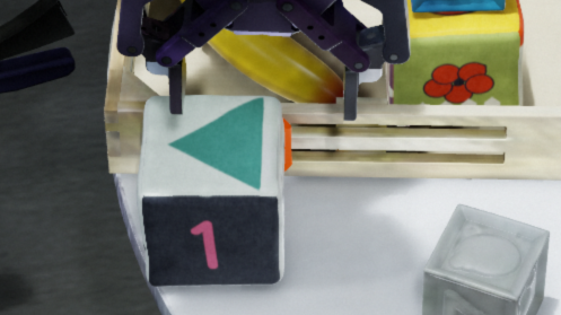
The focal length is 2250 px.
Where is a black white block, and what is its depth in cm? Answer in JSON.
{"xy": [190, 164], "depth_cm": 125.5}
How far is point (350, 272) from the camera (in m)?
1.294
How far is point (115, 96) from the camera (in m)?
1.338
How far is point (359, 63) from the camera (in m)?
1.167
